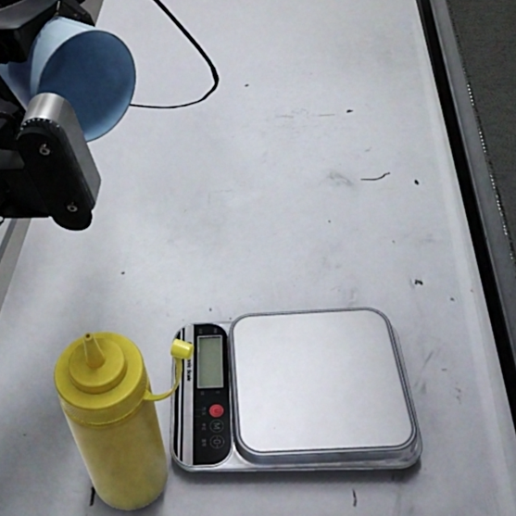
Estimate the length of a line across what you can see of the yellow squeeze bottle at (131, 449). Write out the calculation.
True size ≈ 6.2 cm
Opposite edges: (83, 460), (162, 443)
Size in the image = √((162 − 83)² + (460 − 443)²) = 81 px
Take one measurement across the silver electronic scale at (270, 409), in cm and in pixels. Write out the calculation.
True size ≈ 14.3 cm
Opposite edges: (293, 311), (296, 470)
Size in the image = √((296 − 293)² + (470 − 311)²) = 159 px
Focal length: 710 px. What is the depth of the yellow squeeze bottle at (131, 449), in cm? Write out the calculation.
Distance = focal length × true size / size in the image = 710 × 6.2 / 81 = 54.3 cm
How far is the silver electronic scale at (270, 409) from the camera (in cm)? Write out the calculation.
Distance = focal length × true size / size in the image = 710 × 14.3 / 159 = 63.9 cm
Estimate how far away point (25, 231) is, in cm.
185.7
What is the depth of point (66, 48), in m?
0.512
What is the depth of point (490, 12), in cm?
83.8
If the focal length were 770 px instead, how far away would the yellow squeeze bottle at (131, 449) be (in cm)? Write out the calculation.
Distance = focal length × true size / size in the image = 770 × 6.2 / 81 = 58.9 cm
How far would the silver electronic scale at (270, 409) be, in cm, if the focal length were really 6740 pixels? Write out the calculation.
Distance = focal length × true size / size in the image = 6740 × 14.3 / 159 = 606.2 cm
